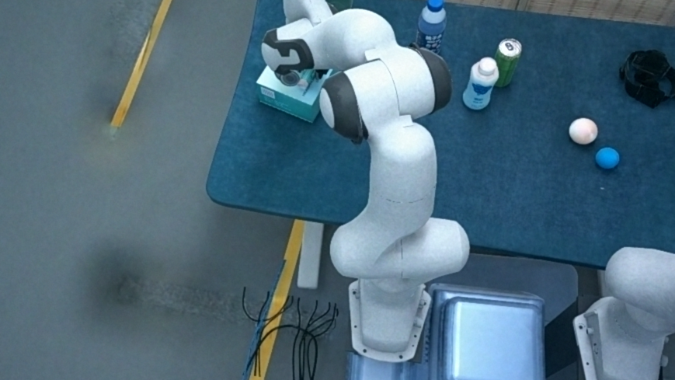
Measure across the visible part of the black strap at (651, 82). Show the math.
Physical size ≈ 14.8 cm
Opposite edges: (632, 52), (663, 101)
Size in pixels = sqrt((663 - 632)^2 + (101 - 52)^2) = 58 px
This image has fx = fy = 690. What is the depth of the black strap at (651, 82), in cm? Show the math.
Depth = focal length * physical size / size in pixels = 690 * 14.8 / 58 = 176.1 cm
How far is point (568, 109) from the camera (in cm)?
176.4
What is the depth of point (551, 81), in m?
1.805
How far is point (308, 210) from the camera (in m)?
1.707
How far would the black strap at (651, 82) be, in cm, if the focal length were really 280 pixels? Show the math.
Depth = focal length * physical size / size in pixels = 280 * 14.8 / 58 = 71.4 cm
